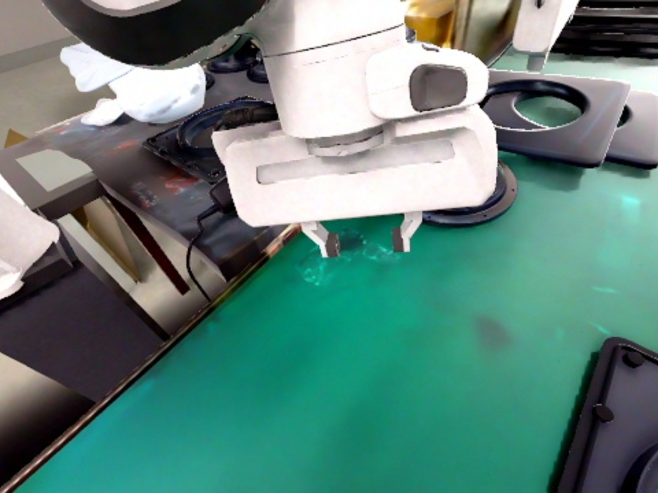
Depth of the spot at pixel 380,251 from the viewer? No need to be exact.
41 cm
So how far away from us is the spot at pixel 7,485 in this picture? No need to be exact.
27 cm
What is the distance between the spot at pixel 480,95 and the spot at pixel 7,485, measured point to point? No need to be exact.
47 cm
The spot at pixel 380,251 is how far from the spot at pixel 591,304? No need to be exact.
24 cm
Where along the depth axis is the spot at pixel 653,66, counting from the camera? No need to be exact.
70 cm
Could you estimate how far the spot at pixel 119,455 is from the camera? No need to be exact.
28 cm
